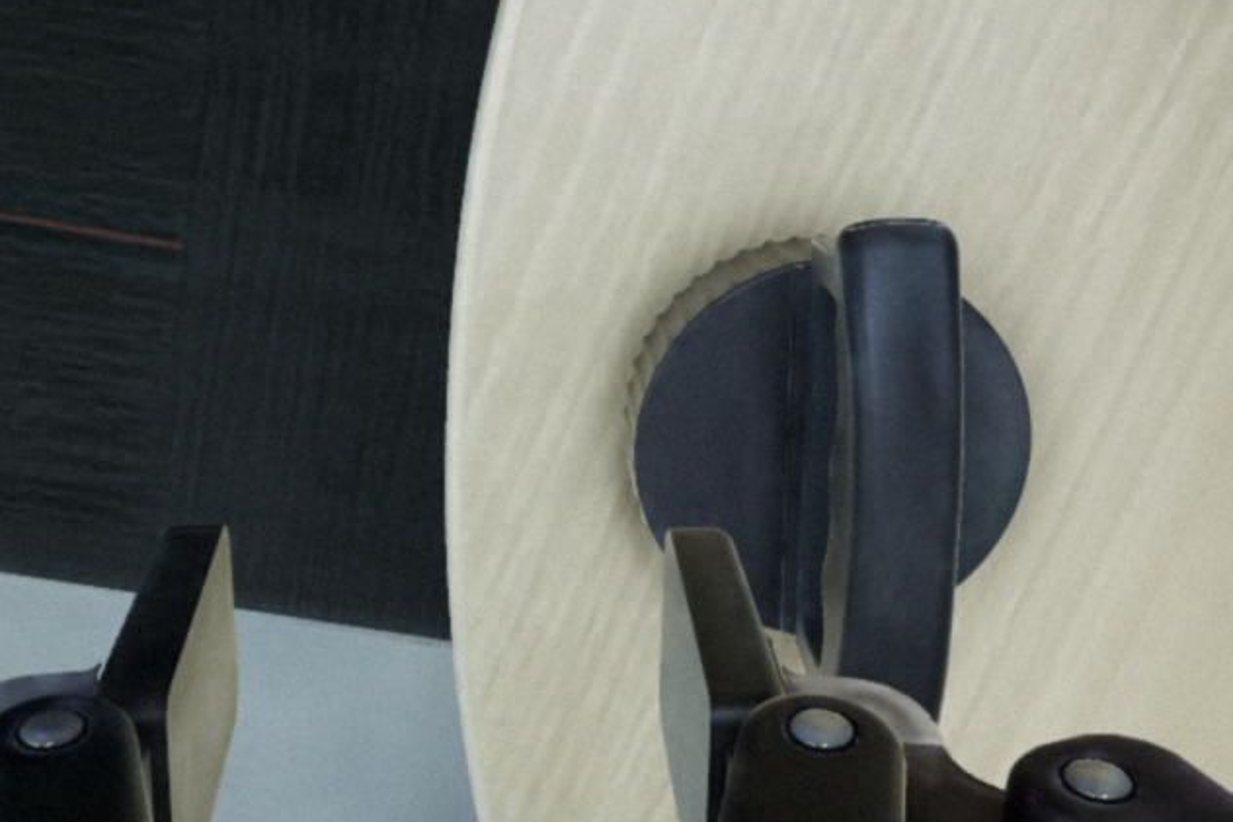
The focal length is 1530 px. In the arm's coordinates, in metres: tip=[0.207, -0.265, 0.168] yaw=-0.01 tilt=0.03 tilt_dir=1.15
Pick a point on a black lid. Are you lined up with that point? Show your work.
Black lid: pixel (896, 442)
Where the gripper would land: (456, 320)
Error right in the image ≈ 0.061 m
Error up in the image ≈ 0.000 m
Image right, in the arm's axes = (cos(yaw), sin(yaw)) = (cos(-0.01), sin(-0.01)) = (1.000, -0.010)
Image up, in the arm's axes = (-sin(yaw), cos(yaw)) = (0.010, 1.000)
Move = error right · image right + error up · image up = 0.061 · (1.000, -0.010) + 0.000 · (0.010, 1.000) = (0.061, -0.001) m
New position = tip + move = (0.207, -0.265) + (0.061, -0.001) = (0.268, -0.266) m
Distance to move = √(0.061² + (-0.001)²) = 0.061 m
Lined up (within 0.02 m)? 0.061 ≥ 0.02, so no
